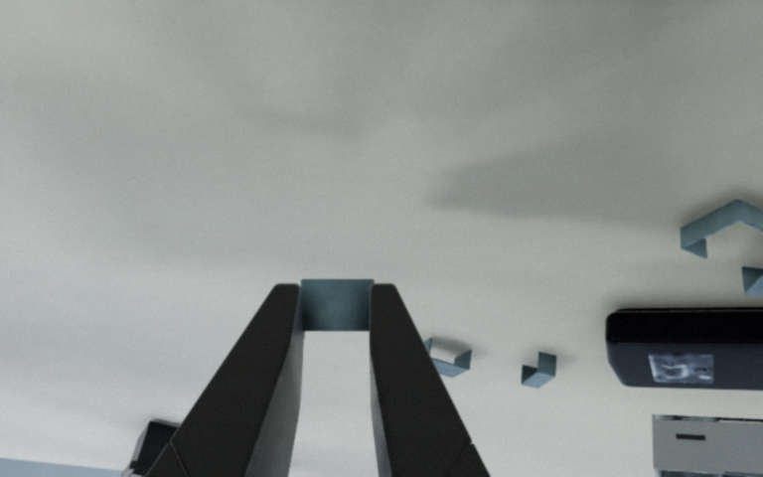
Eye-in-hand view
What lateral offset do the fingertips have to make up to be aligned with the staple at [716, 222]?
Right 64 mm.
do i go right to grab the black stapler at [688, 360]?
Yes.
